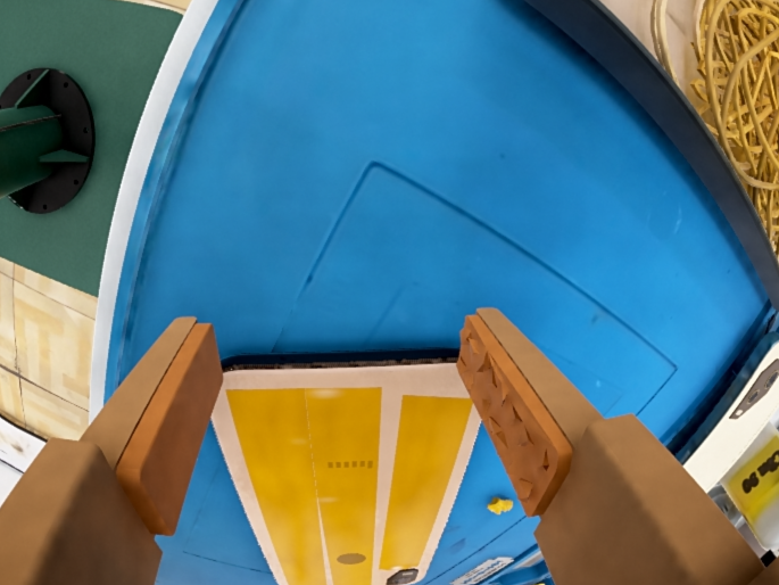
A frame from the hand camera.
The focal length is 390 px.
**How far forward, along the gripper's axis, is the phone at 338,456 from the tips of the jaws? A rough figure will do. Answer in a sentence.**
The axial distance from the jaws to the phone at 338,456 is 2 centimeters.

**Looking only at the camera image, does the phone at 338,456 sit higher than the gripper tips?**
No.

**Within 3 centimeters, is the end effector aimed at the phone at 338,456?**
No.

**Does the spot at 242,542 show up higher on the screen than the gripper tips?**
No.

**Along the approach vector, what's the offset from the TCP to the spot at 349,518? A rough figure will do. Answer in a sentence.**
Looking down the gripper's axis, the fingertips are behind the spot at 349,518 by 2 centimeters.

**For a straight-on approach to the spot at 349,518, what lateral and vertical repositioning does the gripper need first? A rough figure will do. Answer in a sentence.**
Pointing the fingers straight at the spot at 349,518 calls for a shift of 0 centimeters right and 9 centimeters down.

